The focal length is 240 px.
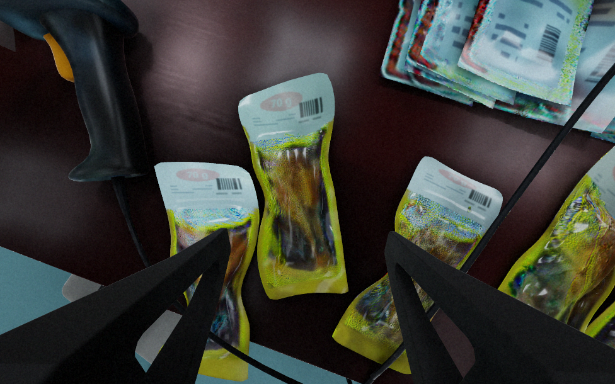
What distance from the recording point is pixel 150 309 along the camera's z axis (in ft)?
0.20

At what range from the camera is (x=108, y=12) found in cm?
18.0

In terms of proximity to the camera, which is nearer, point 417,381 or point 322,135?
point 417,381

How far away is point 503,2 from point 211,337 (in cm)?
32.4

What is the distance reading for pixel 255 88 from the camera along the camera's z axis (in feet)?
0.71

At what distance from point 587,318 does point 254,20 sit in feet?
1.21

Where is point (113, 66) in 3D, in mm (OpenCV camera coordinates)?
(-149, -96, 188)

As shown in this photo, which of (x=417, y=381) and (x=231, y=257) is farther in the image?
(x=231, y=257)

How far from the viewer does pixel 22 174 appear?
0.726 feet

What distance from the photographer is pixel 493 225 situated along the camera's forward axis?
0.16 meters

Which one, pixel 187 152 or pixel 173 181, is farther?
pixel 187 152

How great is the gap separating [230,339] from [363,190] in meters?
0.17

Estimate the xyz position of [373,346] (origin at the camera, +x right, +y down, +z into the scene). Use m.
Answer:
(0.054, 0.127, 0.199)

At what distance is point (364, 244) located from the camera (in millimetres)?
209

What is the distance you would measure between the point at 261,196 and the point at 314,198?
0.05 meters

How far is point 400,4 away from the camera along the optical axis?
0.690 feet

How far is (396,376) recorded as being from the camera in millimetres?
204
